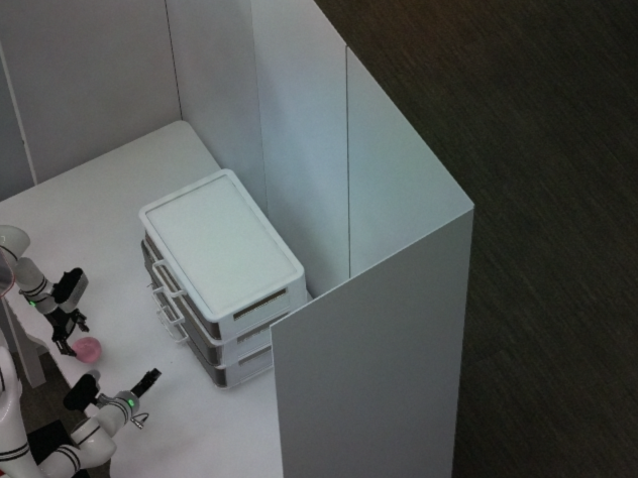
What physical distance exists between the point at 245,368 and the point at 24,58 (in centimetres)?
84.9

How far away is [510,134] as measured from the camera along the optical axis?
515.1 cm

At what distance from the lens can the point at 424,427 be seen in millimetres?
3342

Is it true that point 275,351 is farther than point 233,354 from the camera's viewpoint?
No

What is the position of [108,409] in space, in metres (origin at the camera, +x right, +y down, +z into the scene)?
(-0.419, 0.340, 3.413)

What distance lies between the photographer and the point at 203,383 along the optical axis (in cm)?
382.4

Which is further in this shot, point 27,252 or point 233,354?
point 27,252

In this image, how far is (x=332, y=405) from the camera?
119.42 inches

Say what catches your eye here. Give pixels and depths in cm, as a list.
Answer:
- white drawer cabinet (224, 312): 357.9 cm

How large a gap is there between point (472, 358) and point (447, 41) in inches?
45.52

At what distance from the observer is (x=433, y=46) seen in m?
5.359

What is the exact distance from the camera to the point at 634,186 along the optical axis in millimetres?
5030

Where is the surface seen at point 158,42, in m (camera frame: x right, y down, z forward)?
(-0.376, -0.461, 4.033)

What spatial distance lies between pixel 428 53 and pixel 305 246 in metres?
1.641

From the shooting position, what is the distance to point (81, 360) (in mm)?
3831

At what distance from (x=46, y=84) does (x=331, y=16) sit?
1.690 metres

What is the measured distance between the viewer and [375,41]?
17.641ft

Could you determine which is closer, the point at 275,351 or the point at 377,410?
the point at 275,351
